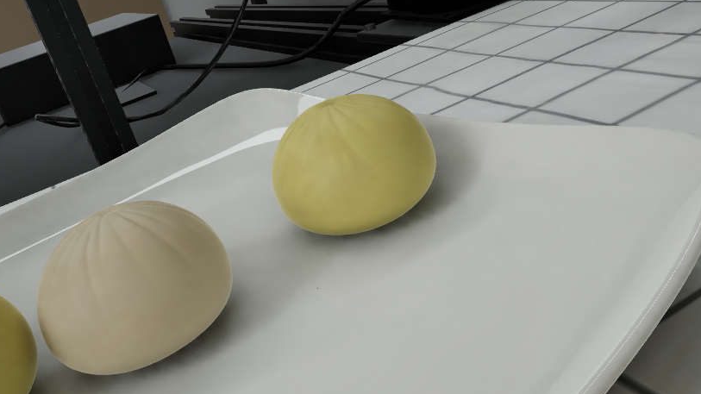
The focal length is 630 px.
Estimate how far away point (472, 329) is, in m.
0.139
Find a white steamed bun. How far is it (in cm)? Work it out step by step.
Location: (169, 272)
Endpoints: (40, 329), (220, 239)
Size in the image = √((220 - 40)² + (329 - 239)²) = 201 px
True size ≈ 4.8 cm
Distance = focal length · true size / size in the image = 630 · 4.8 / 201 = 15.0 cm
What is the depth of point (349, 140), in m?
0.180
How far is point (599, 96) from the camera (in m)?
0.252
